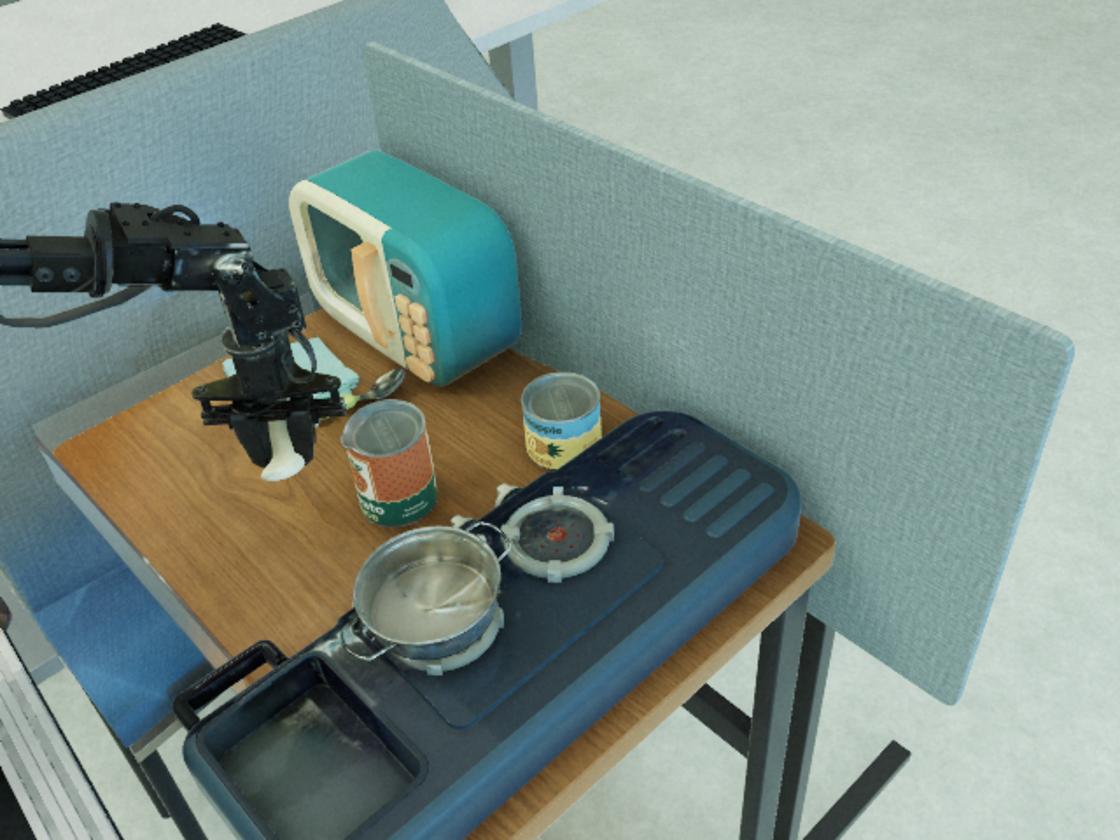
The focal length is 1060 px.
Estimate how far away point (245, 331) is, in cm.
68.7
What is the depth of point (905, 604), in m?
0.831
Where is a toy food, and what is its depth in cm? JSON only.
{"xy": [277, 471], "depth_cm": 75.0}
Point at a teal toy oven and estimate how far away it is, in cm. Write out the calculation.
Pixel: (403, 233)
Opposite edges: (294, 185), (519, 335)
Apparent size = √((519 − 294)² + (335 − 185)²) = 270 px
Actual size ≈ 25.5 cm
Distance from the camera = focal length × actual size / apparent size = 1060 × 25.5 / 270 = 100.1 cm
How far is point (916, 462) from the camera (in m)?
0.746
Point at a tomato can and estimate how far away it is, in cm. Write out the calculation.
Pixel: (380, 455)
Opposite edges: (375, 402), (410, 524)
Apparent size = √((410 − 375)² + (524 − 402)²) = 127 px
Actual size ≈ 10.5 cm
Distance from the camera = focal length × actual size / apparent size = 1060 × 10.5 / 127 = 87.6 cm
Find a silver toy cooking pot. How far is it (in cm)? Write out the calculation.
Pixel: (447, 611)
Opposite edges: (353, 590), (498, 590)
Apparent size = 498 − 353 = 145 px
Actual size ≈ 9.9 cm
Distance from the camera = focal length × actual size / apparent size = 1060 × 9.9 / 145 = 72.4 cm
